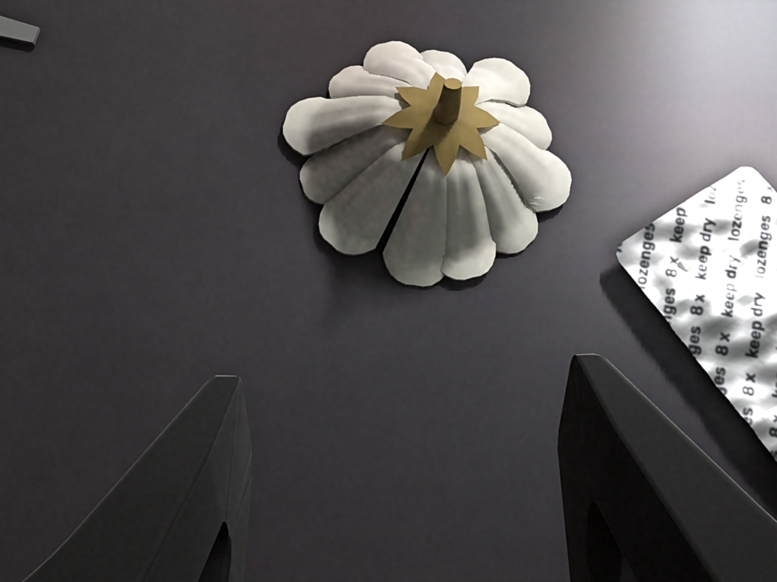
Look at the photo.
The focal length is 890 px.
forward reach from the gripper tips to the spot at pixel (468, 167) ... 3.5 inches
fingertip-to-small grey scrap distance ... 6.6 inches
gripper advance to level with the white flower ornament ... 3.6 inches
the white flower ornament side-to-side offset from the fingertips ... right: 0.8 inches
